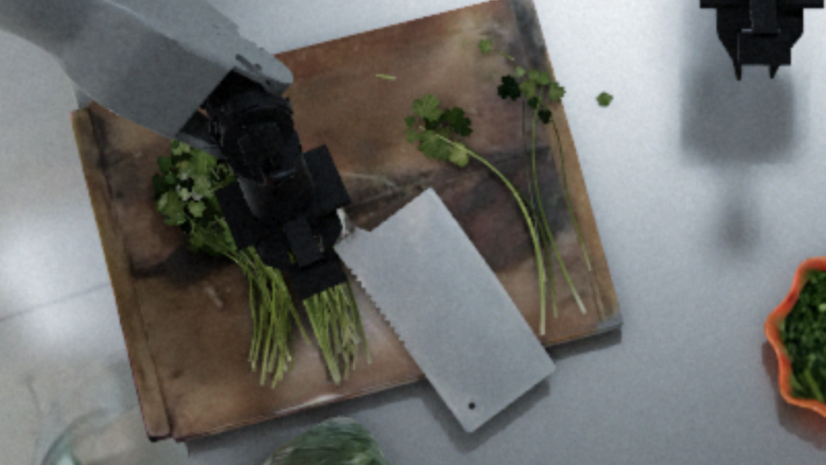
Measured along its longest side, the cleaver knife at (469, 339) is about 0.19 meters.
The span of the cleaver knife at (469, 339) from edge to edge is 0.10 meters.
